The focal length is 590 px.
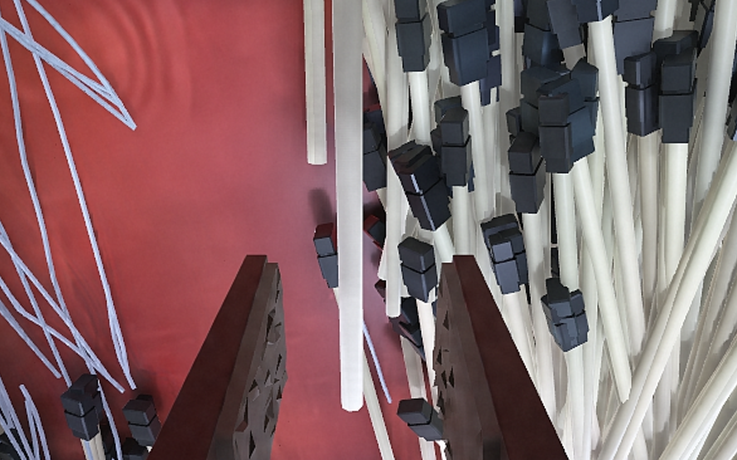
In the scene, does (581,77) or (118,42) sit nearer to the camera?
(581,77)

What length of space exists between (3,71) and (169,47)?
5.6 centimetres

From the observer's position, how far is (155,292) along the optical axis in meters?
0.232

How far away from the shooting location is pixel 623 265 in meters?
0.176

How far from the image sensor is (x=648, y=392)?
0.634 feet

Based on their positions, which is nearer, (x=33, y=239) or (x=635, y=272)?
(x=635, y=272)

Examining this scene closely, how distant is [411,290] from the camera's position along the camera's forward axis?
20.1cm

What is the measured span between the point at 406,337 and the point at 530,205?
84 mm

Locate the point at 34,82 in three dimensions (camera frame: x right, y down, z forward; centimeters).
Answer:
(-11.0, -4.9, 19.5)

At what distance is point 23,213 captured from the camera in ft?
0.708

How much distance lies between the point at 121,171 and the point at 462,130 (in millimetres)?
123

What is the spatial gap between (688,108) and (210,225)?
0.517 ft

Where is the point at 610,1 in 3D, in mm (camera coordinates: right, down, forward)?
(56, -53, 139)

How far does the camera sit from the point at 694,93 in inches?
5.63

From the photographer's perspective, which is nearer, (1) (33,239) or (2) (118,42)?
(2) (118,42)

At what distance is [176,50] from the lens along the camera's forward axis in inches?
7.52

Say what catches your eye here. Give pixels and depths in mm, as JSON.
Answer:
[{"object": "white rod", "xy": [346, 137], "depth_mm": 105}]

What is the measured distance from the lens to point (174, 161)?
20.8 cm
